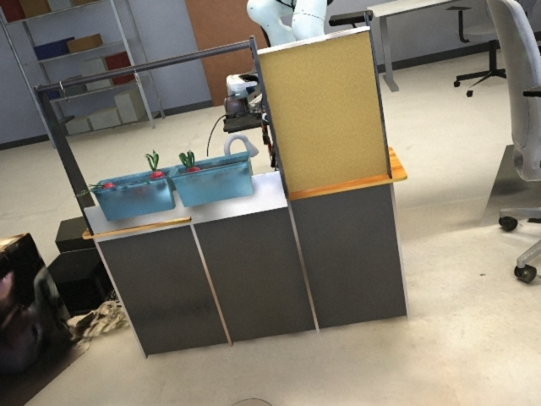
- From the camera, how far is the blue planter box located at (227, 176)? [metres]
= 1.55
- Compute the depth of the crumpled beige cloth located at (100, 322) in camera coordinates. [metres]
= 2.16
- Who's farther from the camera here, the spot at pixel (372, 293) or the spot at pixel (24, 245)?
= spot at pixel (24, 245)
